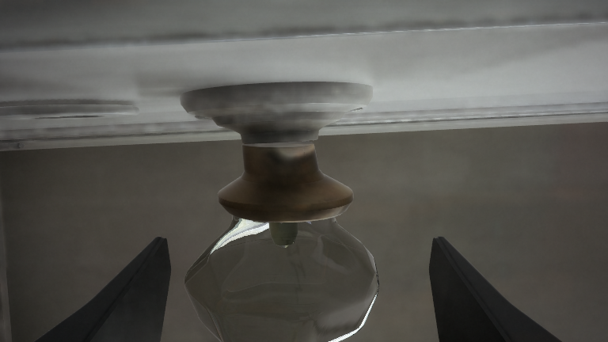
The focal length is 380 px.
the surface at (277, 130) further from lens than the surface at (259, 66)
yes
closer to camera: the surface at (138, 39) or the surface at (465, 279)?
the surface at (138, 39)
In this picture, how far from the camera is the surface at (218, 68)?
approximately 61 millimeters
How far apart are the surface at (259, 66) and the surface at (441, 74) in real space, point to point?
approximately 41 millimeters
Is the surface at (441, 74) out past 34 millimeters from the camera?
yes
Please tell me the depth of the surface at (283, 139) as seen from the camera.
approximately 98 millimeters
